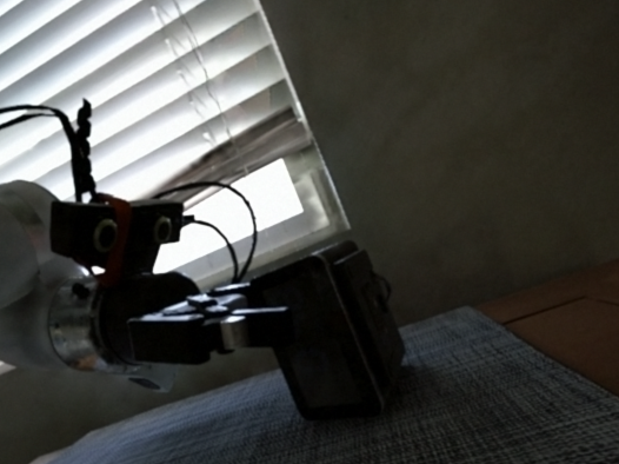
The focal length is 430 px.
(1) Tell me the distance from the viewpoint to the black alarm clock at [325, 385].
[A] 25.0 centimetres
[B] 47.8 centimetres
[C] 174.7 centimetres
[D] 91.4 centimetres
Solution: [A] 25.0 centimetres
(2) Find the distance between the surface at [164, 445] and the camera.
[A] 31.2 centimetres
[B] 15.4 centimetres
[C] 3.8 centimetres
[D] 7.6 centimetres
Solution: [A] 31.2 centimetres
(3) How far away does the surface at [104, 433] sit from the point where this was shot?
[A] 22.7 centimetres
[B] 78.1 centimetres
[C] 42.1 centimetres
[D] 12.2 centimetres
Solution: [C] 42.1 centimetres
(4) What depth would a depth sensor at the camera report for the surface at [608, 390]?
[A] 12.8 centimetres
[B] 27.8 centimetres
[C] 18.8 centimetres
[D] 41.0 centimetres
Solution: [C] 18.8 centimetres
